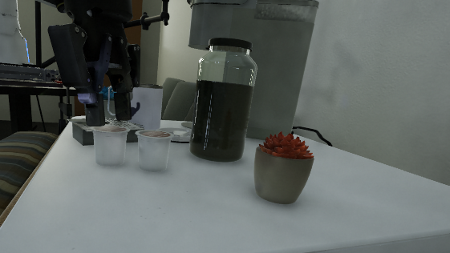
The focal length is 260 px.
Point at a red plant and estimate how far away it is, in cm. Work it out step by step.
Pixel: (293, 164)
Endpoints: (273, 202), (290, 133)
Apparent size = √((290 - 273)² + (202 - 133)²) = 71 px
Real size ≈ 7.6 cm
Distance from the camera = focal length · real size / apparent size = 260 · 7.6 / 71 = 27.8 cm
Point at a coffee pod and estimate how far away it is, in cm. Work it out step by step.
Pixel: (112, 146)
Endpoints: (109, 124), (109, 166)
Apparent size = 166 - 124 = 42 px
Real size ≈ 5.6 cm
Distance from the camera = focal length · real size / apparent size = 260 · 5.6 / 42 = 34.7 cm
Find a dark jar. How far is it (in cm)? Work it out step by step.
Pixel: (220, 102)
Endpoints: (215, 161), (230, 46)
Apparent size = √((230 - 215)² + (161 - 46)²) = 116 px
Real size ≈ 16.7 cm
Distance from the camera = focal length · real size / apparent size = 260 · 16.7 / 116 = 37.4 cm
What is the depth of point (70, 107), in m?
0.838
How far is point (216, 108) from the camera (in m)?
0.384
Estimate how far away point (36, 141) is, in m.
0.597
